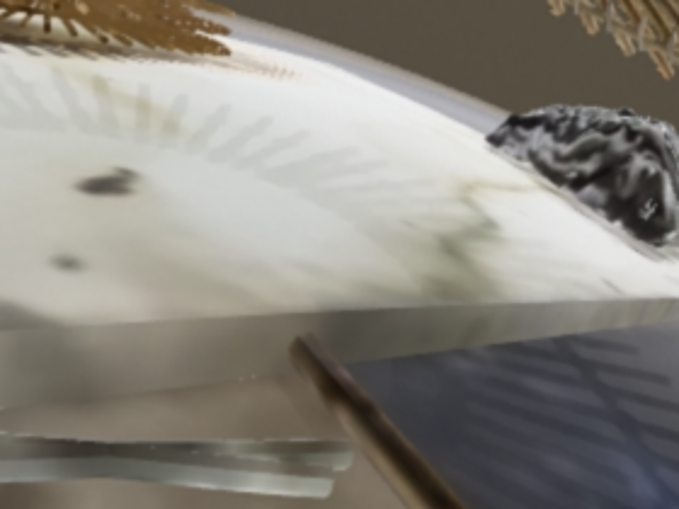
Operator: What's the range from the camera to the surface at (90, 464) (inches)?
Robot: 2.8 inches
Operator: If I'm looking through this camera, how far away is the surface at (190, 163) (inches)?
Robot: 6.7 inches
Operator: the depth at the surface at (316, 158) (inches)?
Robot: 9.0 inches
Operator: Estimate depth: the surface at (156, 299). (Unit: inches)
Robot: 3.7 inches
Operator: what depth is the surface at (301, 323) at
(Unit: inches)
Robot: 4.3 inches
